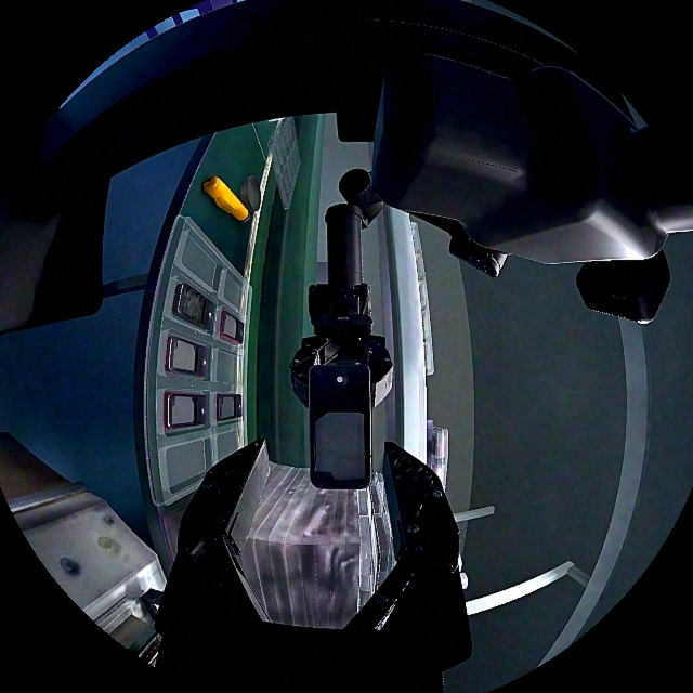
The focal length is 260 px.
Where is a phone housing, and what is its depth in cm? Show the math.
Pixel: (336, 465)
Endpoints: (308, 427), (372, 426)
Size in the image = √((372 − 308)² + (427 − 426)²) = 64 px
True size ≈ 5.3 cm
Depth = focal length × true size / size in the image = 260 × 5.3 / 64 = 21.5 cm
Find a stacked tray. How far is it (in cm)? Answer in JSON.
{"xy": [337, 620], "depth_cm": 21.4}
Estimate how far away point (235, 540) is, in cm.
8.5
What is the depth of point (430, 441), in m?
0.655
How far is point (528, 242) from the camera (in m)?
0.228
